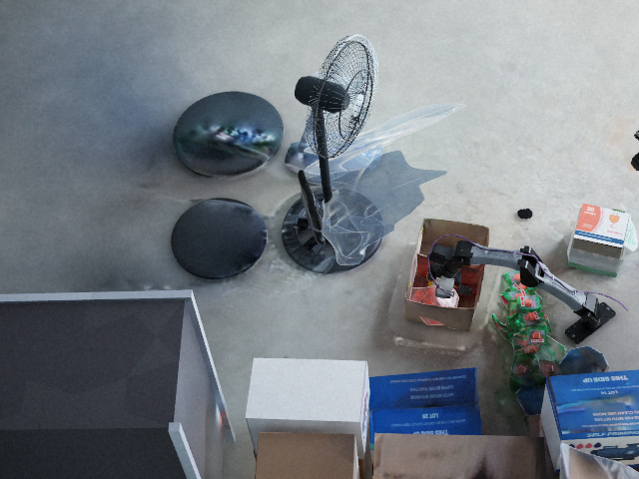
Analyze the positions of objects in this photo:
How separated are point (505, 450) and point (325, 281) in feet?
3.720

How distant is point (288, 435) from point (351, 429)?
0.200m

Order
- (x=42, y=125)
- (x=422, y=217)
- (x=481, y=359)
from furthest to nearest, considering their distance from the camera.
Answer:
(x=42, y=125), (x=422, y=217), (x=481, y=359)

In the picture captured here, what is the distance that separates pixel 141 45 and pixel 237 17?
448mm

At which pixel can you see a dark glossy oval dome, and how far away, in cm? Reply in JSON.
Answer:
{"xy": [208, 124], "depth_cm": 509.5}

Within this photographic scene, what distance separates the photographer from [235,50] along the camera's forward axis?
5381 mm

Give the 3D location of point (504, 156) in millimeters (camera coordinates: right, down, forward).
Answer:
(750, -338, 4945)

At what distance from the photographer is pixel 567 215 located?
15.619 ft

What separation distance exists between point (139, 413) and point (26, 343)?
41.5 centimetres

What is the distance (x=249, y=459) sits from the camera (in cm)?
427.0

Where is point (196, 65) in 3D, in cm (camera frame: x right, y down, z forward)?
(-54.1, -76.4, 534.7)

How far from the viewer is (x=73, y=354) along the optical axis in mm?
3436

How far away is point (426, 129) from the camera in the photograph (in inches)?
198.92

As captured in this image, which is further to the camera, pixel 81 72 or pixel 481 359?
pixel 81 72

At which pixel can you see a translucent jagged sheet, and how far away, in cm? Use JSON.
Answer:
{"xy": [349, 197], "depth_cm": 446.3}

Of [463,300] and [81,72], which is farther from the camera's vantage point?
[81,72]

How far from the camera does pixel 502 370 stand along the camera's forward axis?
14.427 ft

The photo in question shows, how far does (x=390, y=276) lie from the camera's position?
15.277ft

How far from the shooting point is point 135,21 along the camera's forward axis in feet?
18.130
